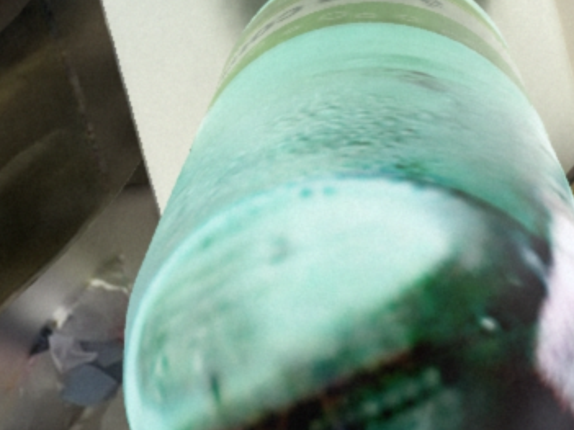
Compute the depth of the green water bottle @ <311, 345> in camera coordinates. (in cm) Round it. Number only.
12
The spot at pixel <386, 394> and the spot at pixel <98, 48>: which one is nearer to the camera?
spot at pixel <386, 394>
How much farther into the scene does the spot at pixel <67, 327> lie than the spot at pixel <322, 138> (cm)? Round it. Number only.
60
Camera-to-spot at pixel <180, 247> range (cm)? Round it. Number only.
14
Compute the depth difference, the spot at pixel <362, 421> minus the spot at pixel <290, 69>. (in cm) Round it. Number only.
-7
